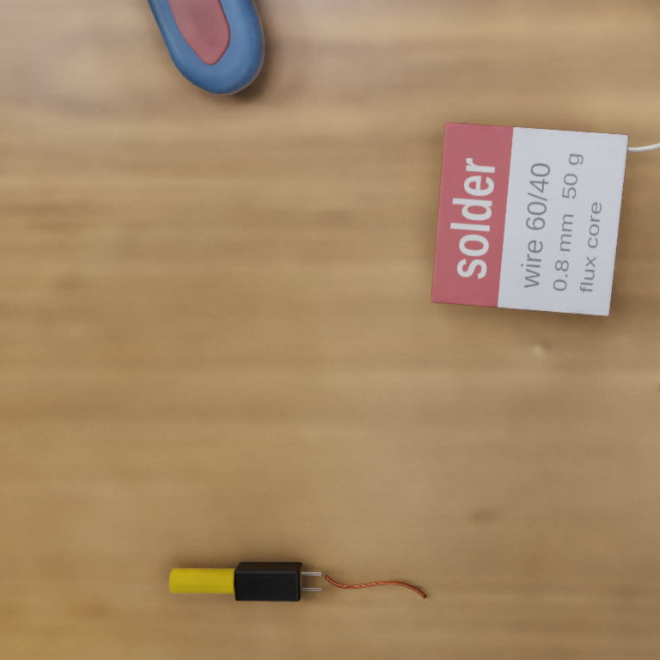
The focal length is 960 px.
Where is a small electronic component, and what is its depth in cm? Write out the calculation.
Location: (186, 582)
Endpoints: (169, 581), (303, 581)
Span in the image = 303 − 169 = 134 px
Real span ≈ 3.3 cm
Depth = focal length × real span ÷ span in the image = 960 × 3.3 ÷ 134 = 23.6 cm
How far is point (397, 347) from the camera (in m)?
0.226
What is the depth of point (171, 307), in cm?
22.8
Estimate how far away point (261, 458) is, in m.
0.232
